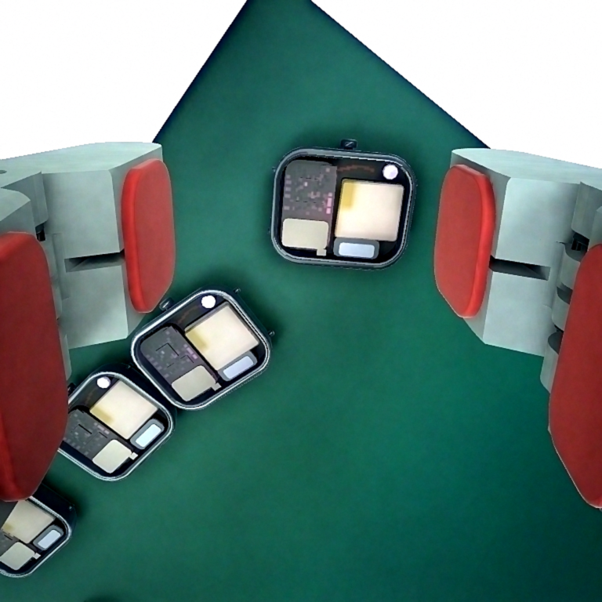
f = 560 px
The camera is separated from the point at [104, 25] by 16 cm.
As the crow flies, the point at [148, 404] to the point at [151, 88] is 11 cm.
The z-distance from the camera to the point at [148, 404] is 21 cm.
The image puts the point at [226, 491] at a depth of 23 cm.
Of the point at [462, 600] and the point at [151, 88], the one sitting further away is the point at [462, 600].
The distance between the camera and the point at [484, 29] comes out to 17 cm.
